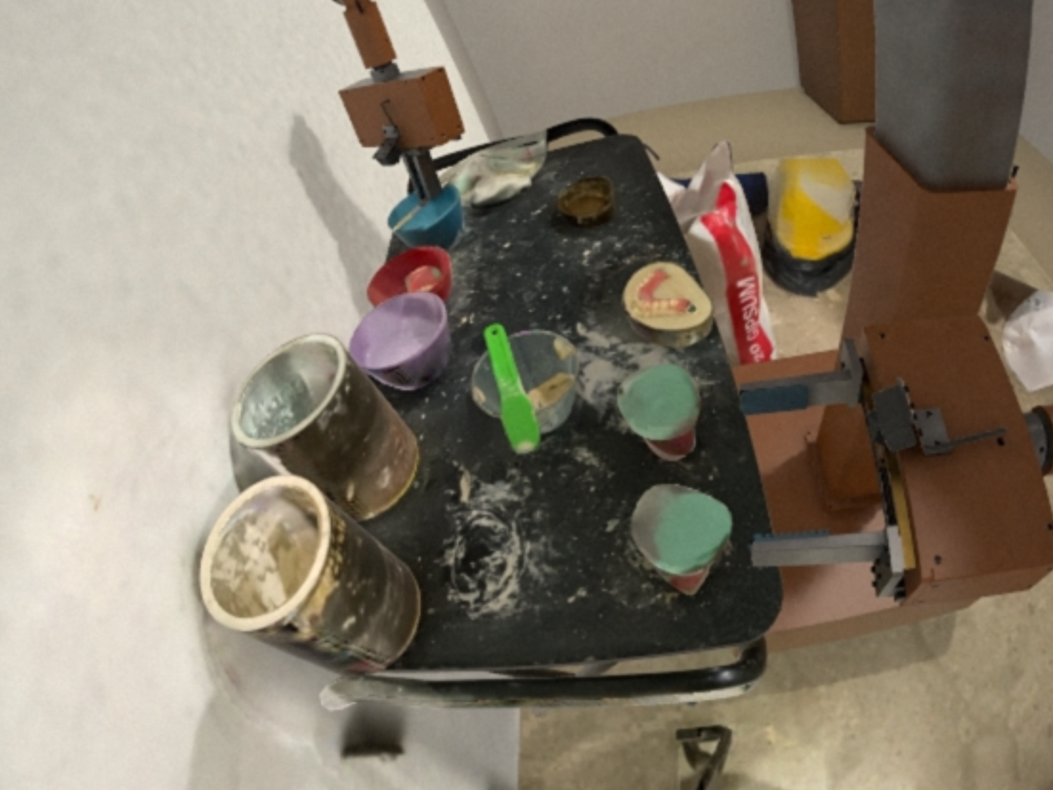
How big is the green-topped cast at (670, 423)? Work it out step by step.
Physical size ≈ 7.6 cm
Opposite edges: (643, 369), (686, 455)
Size in the image = √((686 − 643)² + (455 − 369)²) = 96 px
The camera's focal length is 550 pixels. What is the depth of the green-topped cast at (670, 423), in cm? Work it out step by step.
Distance = focal length × physical size / size in the image = 550 × 7.6 / 96 = 43.5 cm
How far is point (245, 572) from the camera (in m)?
0.421
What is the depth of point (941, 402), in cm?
21.0
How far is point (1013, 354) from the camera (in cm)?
88.8
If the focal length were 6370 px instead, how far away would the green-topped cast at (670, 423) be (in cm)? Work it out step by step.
Distance = focal length × physical size / size in the image = 6370 × 7.6 / 96 = 504.3 cm
